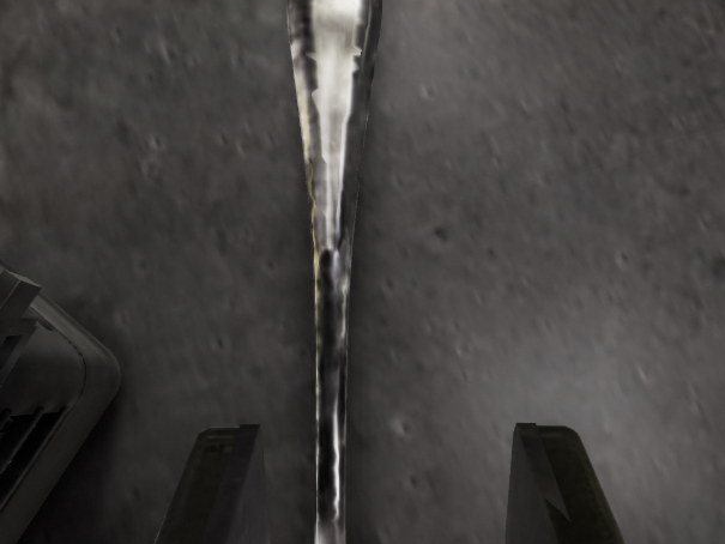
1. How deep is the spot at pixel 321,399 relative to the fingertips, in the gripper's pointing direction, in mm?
About 33 millimetres.
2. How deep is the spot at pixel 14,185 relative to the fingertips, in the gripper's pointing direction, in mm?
About 62 millimetres.
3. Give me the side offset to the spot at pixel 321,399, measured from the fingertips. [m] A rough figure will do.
Left by 0.01 metres.
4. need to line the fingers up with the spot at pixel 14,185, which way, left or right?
Left.
